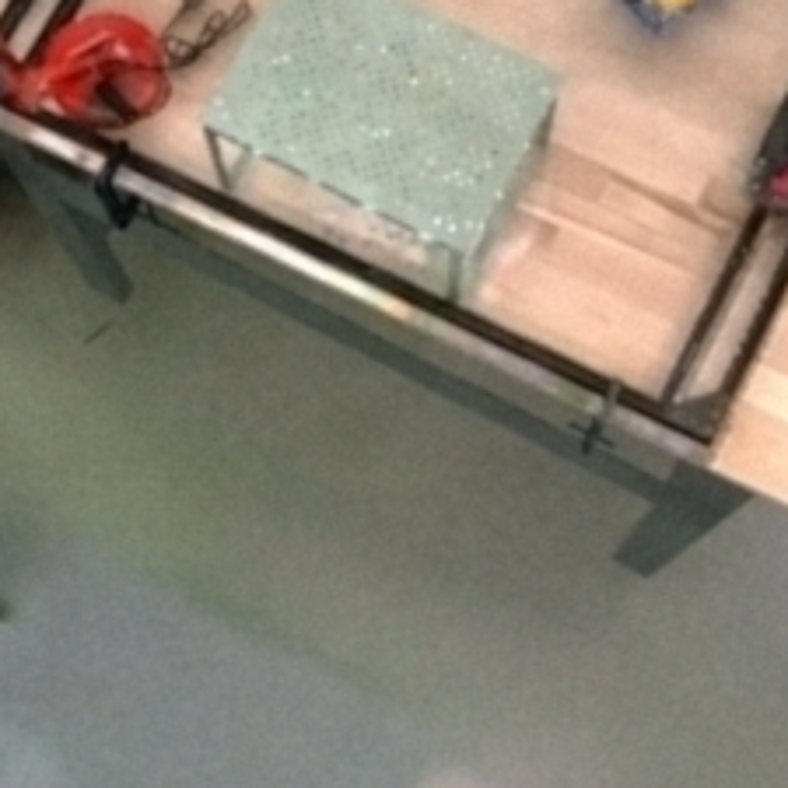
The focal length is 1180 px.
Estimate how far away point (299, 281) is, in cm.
226.1
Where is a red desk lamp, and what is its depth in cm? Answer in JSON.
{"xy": [103, 57], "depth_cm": 133.3}
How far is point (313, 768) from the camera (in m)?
2.107
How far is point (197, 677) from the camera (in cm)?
214.2
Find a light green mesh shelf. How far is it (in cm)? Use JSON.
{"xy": [457, 239], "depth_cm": 122.3}
